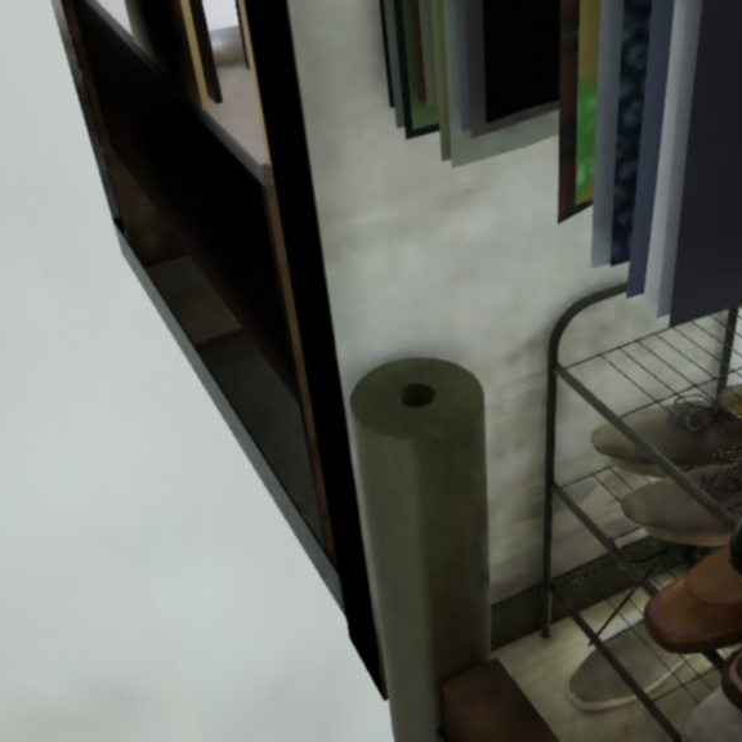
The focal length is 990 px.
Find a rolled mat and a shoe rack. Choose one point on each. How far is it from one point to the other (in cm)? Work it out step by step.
Rolled mat: at (438, 586), depth ~ 113.1 cm
Shoe rack: at (563, 374), depth ~ 119.0 cm
Difference across the image ~ 28.6 cm
Depth difference = 119.0 - 113.1 = 5.9 cm
Distance = sqrt(difference across the image**2 + depth difference**2) = sqrt(28.6**2 + 5.9**2) = 29.2 cm
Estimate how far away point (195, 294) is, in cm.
239.5
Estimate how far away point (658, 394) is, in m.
1.36
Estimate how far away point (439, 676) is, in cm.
123.4
